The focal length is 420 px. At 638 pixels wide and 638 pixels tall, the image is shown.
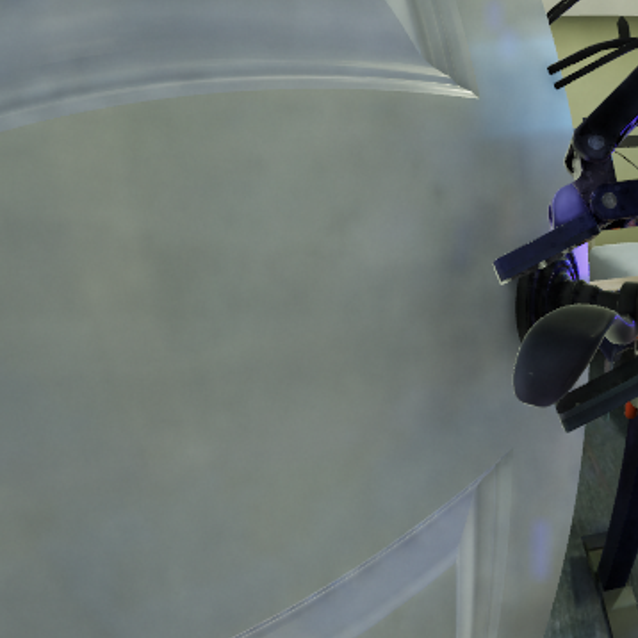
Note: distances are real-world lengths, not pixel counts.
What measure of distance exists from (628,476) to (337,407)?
80.3cm

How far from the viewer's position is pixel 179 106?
9.6 cm

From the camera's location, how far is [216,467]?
0.373 ft

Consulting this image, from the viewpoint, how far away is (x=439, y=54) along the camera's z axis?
0.151 metres

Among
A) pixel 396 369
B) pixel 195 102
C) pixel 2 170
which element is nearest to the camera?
pixel 2 170

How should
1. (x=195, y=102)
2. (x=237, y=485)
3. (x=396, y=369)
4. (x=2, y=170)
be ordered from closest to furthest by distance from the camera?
(x=2, y=170), (x=195, y=102), (x=237, y=485), (x=396, y=369)

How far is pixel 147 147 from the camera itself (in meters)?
0.093

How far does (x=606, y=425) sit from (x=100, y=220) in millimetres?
1788

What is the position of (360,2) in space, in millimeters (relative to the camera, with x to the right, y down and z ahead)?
(14, -116, 125)

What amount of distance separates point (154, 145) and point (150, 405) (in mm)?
66

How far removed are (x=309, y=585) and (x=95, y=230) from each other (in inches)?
5.47

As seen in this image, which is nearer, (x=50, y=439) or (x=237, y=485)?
(x=50, y=439)

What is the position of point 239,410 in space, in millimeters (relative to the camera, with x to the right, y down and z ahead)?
(-22, 26, 116)

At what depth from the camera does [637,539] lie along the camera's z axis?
2.012 feet

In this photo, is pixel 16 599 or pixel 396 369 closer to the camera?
pixel 16 599

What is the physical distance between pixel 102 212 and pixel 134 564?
0.098 m

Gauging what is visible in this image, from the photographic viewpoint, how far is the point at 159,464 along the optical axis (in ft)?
0.343

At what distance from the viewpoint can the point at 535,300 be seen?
0.181 meters

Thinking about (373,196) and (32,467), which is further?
(373,196)

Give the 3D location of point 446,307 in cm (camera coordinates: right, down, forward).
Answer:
(4.8, -0.4, 15.6)

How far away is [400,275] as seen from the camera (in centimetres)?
14.1

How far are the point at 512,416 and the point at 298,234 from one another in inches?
5.78

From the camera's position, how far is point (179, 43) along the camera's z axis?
0.101 m
